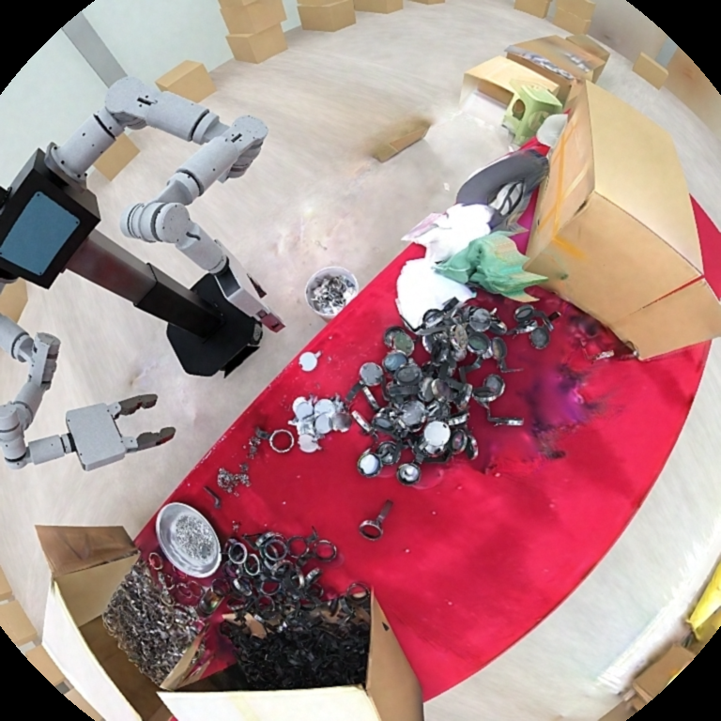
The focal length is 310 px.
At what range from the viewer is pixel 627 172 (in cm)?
43.9

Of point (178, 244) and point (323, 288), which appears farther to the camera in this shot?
point (323, 288)

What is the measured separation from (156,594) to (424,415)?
1.244 meters

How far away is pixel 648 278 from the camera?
533 mm

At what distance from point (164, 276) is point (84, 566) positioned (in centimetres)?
112.7

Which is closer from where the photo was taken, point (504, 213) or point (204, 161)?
point (204, 161)

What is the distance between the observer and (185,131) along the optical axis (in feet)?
1.557

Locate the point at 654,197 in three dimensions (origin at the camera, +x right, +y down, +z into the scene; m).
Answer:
(0.710, -0.393, 0.423)

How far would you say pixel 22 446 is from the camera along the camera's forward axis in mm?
346

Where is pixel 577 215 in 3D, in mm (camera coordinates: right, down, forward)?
(492, -328, 523)

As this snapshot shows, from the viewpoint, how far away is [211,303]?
1477mm

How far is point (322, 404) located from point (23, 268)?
99.2 cm

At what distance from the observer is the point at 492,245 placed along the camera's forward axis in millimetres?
722

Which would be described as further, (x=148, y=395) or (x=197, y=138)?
(x=148, y=395)

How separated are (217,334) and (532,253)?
142.8 cm

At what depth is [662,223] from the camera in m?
0.409

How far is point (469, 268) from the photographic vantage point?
0.822 metres

